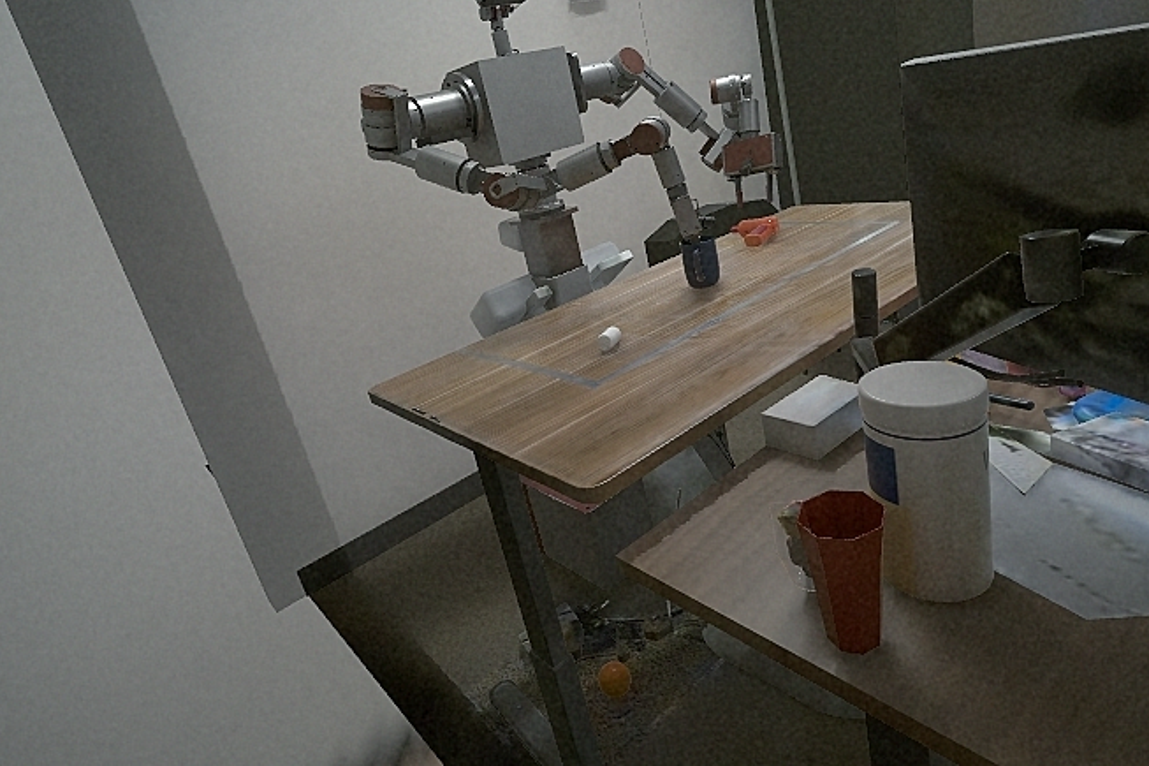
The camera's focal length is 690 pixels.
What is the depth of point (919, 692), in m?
0.60
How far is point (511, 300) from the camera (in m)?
1.97
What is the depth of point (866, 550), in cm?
60.2
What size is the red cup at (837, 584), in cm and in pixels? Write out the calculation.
Physical size: about 14.9 cm
Edges: (836, 647), (841, 489)
Size in pixels = sqrt((841 - 836)^2 + (647 - 489)^2) = 158 px
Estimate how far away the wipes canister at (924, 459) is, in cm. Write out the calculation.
Physical size: about 23.6 cm
Edges: (922, 360), (929, 600)
Size in pixels = sqrt((929 - 922)^2 + (600 - 360)^2) = 240 px
Distance = focal length * physical size / size in pixels = 690 * 23.6 / 240 = 67.9 cm
